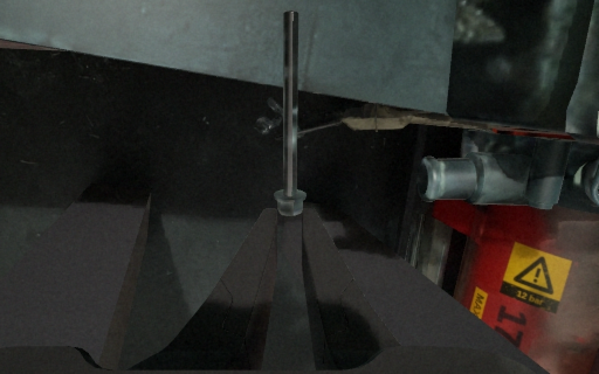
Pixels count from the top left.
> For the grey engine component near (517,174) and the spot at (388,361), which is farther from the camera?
the grey engine component near (517,174)
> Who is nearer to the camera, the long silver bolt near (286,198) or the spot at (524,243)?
the long silver bolt near (286,198)
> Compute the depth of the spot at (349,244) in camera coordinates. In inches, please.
33.8 in
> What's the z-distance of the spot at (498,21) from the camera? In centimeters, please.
20.4 cm
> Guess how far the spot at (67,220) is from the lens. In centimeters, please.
74.5 cm
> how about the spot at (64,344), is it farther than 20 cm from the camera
yes
